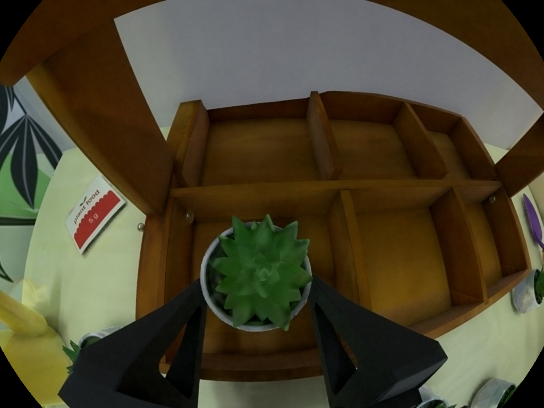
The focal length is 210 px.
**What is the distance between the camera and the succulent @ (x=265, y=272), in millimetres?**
91 mm

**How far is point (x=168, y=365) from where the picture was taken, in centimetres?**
9.0 cm

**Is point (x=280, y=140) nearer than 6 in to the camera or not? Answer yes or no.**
No

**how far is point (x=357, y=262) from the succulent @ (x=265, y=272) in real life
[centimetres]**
6.6 cm

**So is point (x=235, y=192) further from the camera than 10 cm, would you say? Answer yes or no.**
Yes

